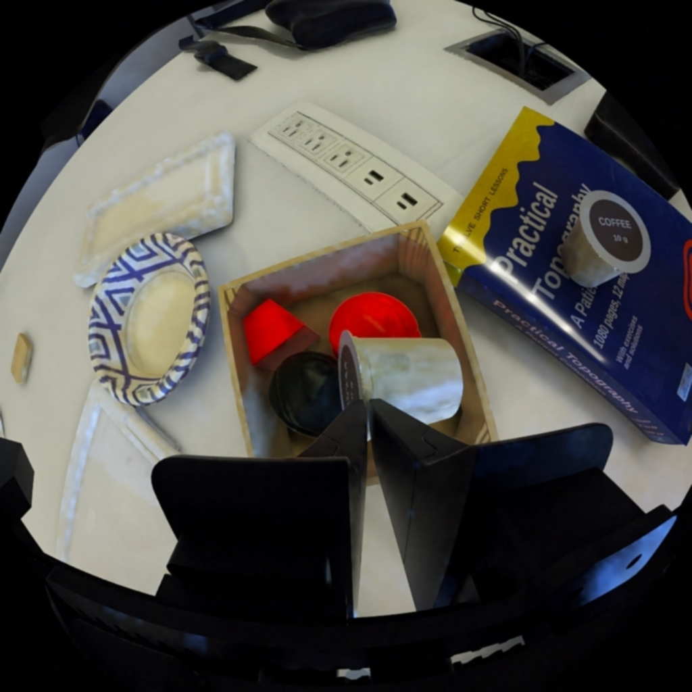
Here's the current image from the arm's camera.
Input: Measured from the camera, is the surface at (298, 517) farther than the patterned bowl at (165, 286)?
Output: no
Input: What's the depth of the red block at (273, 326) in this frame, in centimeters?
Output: approximately 19.2 cm
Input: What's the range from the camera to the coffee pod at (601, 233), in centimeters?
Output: approximately 11.9 cm
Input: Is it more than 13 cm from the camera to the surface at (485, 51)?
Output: yes
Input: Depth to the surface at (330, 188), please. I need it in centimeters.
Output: approximately 24.8 cm
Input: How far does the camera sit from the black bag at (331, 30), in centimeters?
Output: approximately 27.0 cm
